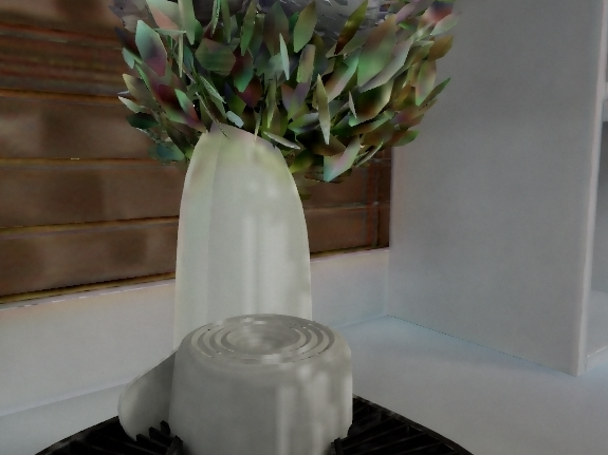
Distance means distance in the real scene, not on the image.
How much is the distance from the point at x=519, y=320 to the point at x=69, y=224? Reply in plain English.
Taking depth into account, the point at x=519, y=320 and the point at x=69, y=224 are 0.438 m apart.

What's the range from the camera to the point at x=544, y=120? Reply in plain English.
The camera is separated from the point at x=544, y=120 by 0.482 m.

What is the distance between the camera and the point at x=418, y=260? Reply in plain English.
The point at x=418, y=260 lies at roughly 0.609 m from the camera.

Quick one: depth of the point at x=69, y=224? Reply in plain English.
From where the picture was taken, the point at x=69, y=224 is about 0.489 m away.

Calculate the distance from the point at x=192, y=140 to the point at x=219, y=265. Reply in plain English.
Taking depth into account, the point at x=192, y=140 and the point at x=219, y=265 are 0.088 m apart.

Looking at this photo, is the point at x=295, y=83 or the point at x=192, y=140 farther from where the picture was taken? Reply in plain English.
In terms of distance to the camera, between the point at x=295, y=83 and the point at x=192, y=140 the larger belongs to the point at x=192, y=140.

